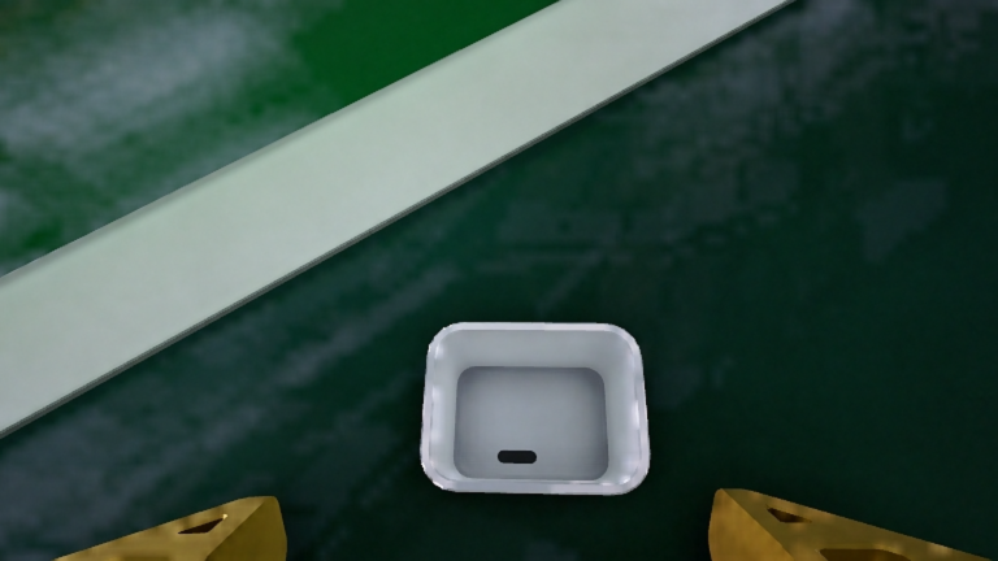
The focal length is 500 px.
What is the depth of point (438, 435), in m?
0.093
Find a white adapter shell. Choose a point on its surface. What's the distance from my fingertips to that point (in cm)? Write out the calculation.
Where the fingertips would meet: at (497, 509), depth: about 9.1 cm
White adapter shell: at (487, 379), depth: about 11.9 cm
Ahead = object depth - fingertip depth = 11.9 - 9.1 = 2.8 cm
Right of the fingertips: about -0.2 cm
Down from the fingertips: about -1.8 cm
Straight-line distance = sqrt(ahead^2 + right^2 + down^2) = sqrt(2.8^2 + (-0.2)^2 + (-1.8)^2) = 3.3 cm
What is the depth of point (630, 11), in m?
0.162
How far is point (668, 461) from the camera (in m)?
0.114
